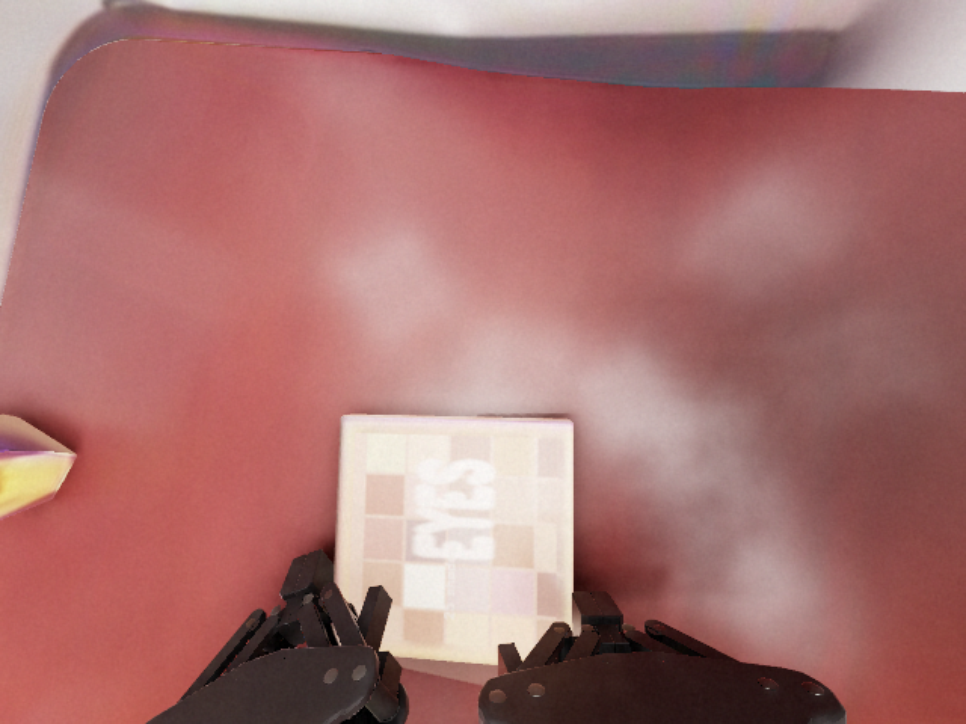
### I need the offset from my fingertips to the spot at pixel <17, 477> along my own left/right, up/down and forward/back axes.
10.2 inches to the left; 2.0 inches up; 0.9 inches forward.

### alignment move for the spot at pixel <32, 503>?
10.5 inches to the left; 1.4 inches up.

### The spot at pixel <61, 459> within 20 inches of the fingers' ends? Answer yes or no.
Yes.

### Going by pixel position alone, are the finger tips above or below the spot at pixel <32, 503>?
Below.

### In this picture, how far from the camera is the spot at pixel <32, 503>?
8.2 inches.

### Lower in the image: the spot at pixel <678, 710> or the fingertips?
The spot at pixel <678, 710>.

